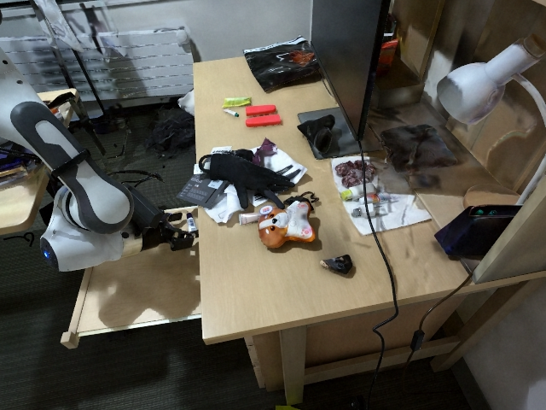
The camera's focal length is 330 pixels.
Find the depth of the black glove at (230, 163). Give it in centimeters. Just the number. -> 89.0
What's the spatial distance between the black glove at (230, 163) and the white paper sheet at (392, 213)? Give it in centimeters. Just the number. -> 43.5
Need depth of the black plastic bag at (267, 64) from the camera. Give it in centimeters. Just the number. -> 136.5
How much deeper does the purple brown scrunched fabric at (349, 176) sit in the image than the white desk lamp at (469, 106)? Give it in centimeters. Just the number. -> 23.8
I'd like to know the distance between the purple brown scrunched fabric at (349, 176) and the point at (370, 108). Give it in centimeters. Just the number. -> 36.0
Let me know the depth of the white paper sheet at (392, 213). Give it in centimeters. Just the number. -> 81.8
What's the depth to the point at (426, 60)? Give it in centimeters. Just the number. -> 108.5
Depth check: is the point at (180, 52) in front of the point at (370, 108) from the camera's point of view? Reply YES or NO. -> NO.
